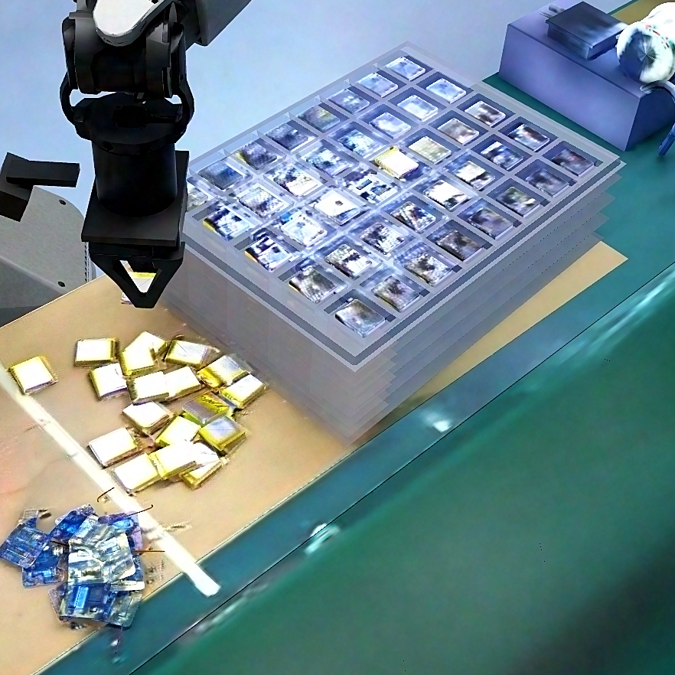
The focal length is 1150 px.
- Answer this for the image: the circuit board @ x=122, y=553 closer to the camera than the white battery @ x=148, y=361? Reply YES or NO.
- YES
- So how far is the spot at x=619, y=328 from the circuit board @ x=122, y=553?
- 20.2 inches
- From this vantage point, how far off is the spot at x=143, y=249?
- 32.6 inches
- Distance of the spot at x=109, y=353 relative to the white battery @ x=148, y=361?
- 1.5 inches
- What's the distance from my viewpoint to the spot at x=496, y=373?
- 40.8 inches
